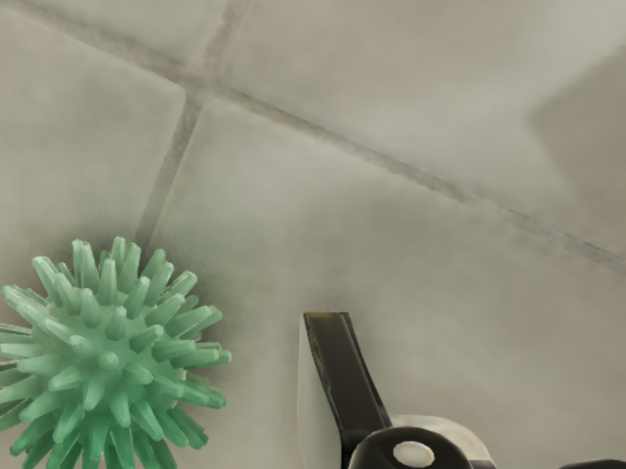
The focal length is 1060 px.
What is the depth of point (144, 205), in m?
0.178
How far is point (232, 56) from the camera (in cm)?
16.2
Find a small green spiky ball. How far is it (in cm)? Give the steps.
Pixel: (89, 335)
Endpoints: (10, 453), (197, 281)
Size in pixels = sqrt((197 - 10)^2 + (453 - 281)^2) = 254 px
Actual size ≈ 3.9 cm
Depth = focal length * actual size / size in pixels = 1060 * 3.9 / 254 = 16.3 cm
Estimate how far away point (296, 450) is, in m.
0.190
